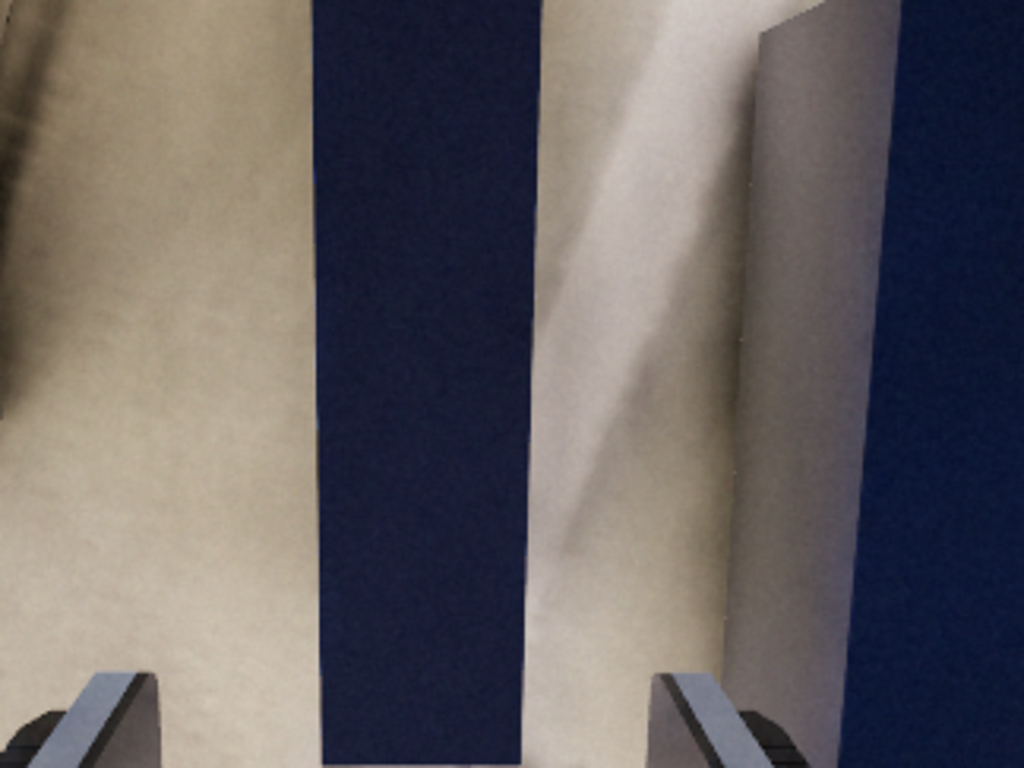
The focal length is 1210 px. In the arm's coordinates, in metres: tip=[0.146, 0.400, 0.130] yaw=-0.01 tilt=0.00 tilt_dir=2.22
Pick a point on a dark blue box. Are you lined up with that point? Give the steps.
Dark blue box: at (409, 693)
Going straight down, the gripper lands at: (409, 622)
Offset right in the image ≈ 0.000 m
Offset up in the image ≈ -0.013 m
Image right, in the arm's axes = (cos(yaw), sin(yaw)) = (cos(-0.01), sin(-0.01)) = (1.000, -0.010)
Image up, in the arm's axes = (-sin(yaw), cos(yaw)) = (0.010, 1.000)
Move = offset right × image right + offset up × image up = 0.000 × (1.000, -0.010) + (-0.013) × (0.010, 1.000) = (0.000, -0.013) m
Goal = tip + move = (0.146, 0.400) + (0.000, -0.013) = (0.146, 0.387) m
Distance to move = √(0.000² + (-0.013)²) = 0.013 m
Lined up (within 0.02 m)? 0.013 < 0.02, so yes
